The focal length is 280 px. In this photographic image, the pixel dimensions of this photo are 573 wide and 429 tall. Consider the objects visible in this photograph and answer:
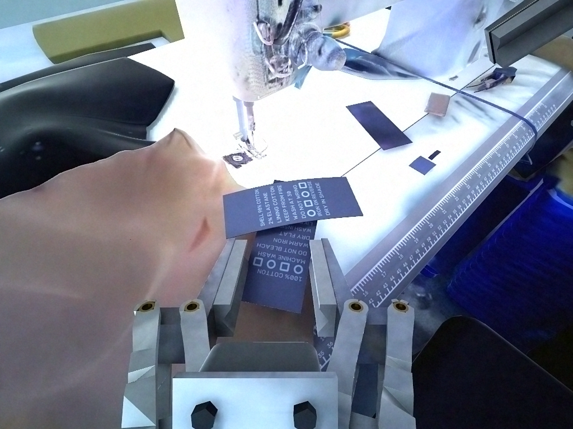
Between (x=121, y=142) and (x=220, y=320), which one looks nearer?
(x=220, y=320)

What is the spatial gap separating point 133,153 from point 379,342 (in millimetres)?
233

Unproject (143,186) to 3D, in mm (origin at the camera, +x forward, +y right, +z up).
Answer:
(230, -115, 23)

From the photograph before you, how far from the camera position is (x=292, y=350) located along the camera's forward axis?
60 millimetres

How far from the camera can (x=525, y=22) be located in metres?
0.132

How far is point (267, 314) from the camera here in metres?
0.211

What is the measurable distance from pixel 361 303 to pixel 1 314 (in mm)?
200

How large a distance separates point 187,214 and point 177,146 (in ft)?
0.268

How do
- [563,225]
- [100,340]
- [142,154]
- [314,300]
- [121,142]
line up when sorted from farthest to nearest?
[563,225], [121,142], [142,154], [100,340], [314,300]

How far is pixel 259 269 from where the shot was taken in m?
0.186

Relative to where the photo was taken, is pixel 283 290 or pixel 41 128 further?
pixel 41 128

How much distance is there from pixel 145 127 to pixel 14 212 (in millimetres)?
187

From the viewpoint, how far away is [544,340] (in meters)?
0.782

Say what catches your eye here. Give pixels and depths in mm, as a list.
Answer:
- small brown slab (440, 101): 380 mm
- dark thread snips (507, 76): 410 mm

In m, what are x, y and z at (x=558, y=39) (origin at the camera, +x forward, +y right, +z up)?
(0.507, 0.483, 0.312)

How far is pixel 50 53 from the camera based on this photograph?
55.3 centimetres

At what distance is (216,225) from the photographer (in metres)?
0.243

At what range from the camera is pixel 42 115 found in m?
0.288
